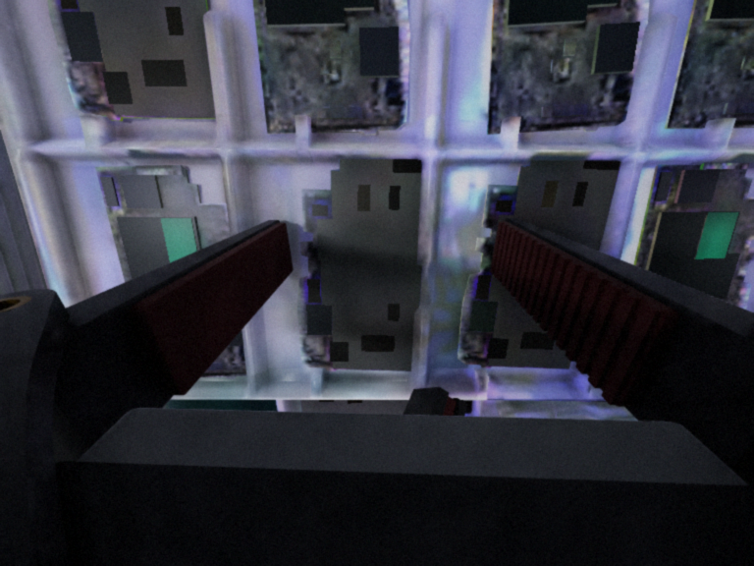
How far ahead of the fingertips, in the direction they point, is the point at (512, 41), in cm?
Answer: 0.5 cm
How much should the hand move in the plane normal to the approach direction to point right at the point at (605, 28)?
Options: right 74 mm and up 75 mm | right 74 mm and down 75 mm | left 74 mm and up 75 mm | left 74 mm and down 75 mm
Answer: right 74 mm and up 75 mm
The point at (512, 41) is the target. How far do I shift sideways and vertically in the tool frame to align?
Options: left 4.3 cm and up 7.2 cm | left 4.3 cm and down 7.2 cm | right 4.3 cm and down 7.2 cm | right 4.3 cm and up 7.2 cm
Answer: right 4.3 cm and up 7.2 cm
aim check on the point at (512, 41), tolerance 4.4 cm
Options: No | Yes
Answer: No
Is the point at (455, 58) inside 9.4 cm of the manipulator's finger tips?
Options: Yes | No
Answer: Yes
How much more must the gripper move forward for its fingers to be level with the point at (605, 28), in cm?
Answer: 0.6 cm
